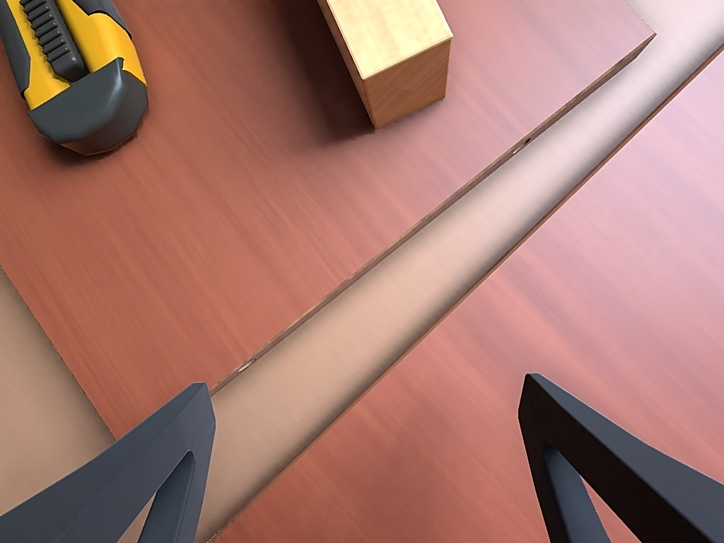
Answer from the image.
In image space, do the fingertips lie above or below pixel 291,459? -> above
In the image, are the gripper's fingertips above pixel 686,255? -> no
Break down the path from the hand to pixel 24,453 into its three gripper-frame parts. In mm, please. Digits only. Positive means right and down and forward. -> -140, +81, +52
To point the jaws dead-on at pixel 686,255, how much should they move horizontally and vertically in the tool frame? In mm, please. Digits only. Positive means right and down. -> +103, -11
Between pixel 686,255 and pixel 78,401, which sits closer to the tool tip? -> pixel 686,255
